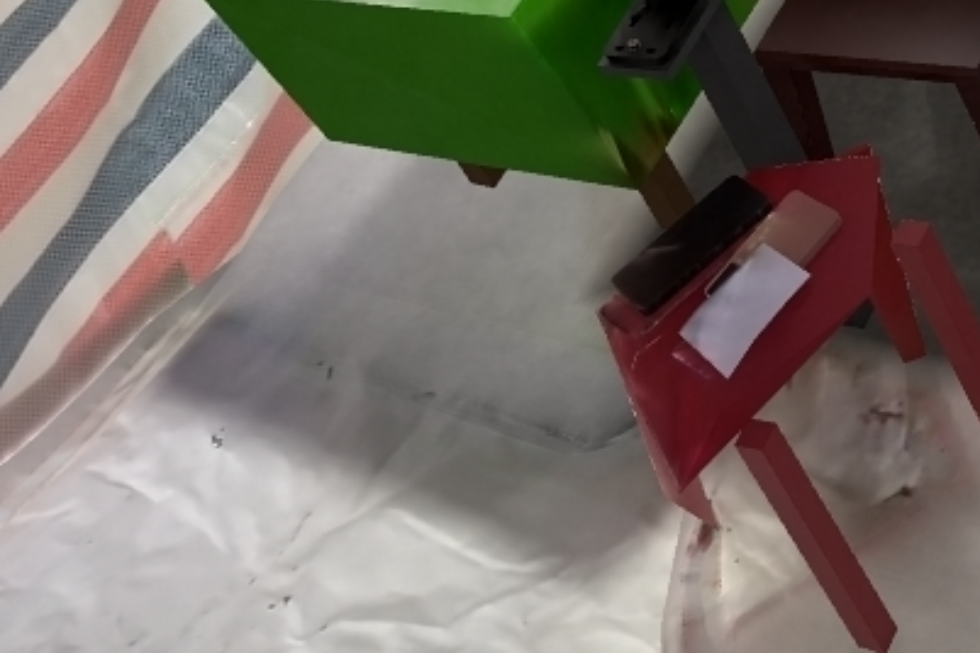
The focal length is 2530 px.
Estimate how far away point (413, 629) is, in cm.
251.7
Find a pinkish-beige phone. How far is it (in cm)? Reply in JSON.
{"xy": [803, 230], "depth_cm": 228.0}
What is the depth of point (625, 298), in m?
2.315
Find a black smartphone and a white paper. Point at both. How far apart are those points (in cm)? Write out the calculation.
Black smartphone: pixel (703, 235), depth ≈ 232.3 cm
White paper: pixel (759, 281), depth ≈ 225.1 cm
Gap across the image ≈ 6.4 cm
Depth gap = 232.3 − 225.1 = 7.2 cm
Total distance = √(gap across the image² + depth gap²) = √(6.4² + 7.2²) = 9.6 cm
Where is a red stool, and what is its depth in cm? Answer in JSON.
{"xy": [700, 415], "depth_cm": 218.4}
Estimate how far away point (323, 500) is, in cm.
266.2
